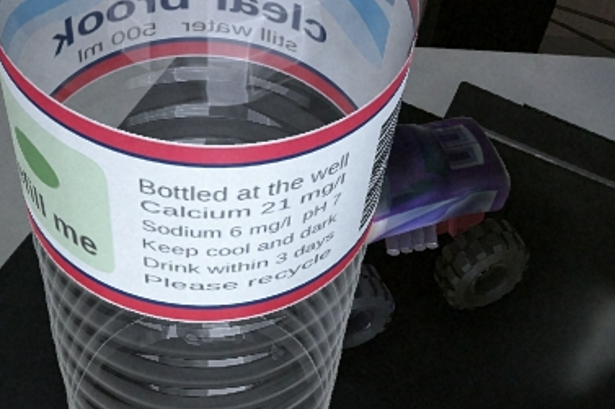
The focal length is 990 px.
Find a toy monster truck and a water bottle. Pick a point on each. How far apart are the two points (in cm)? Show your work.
Toy monster truck: pixel (465, 175), depth ~ 26.3 cm
Water bottle: pixel (193, 313), depth ~ 15.9 cm
Difference across the image ~ 6.6 cm
Depth difference = 26.3 - 15.9 = 10.4 cm
Straight-line distance = sqrt(difference across the image**2 + depth difference**2) = sqrt(6.6**2 + 10.4**2) = 12.3 cm
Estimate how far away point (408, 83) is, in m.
0.637
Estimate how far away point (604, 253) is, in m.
0.316
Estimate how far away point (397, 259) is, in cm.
30.1
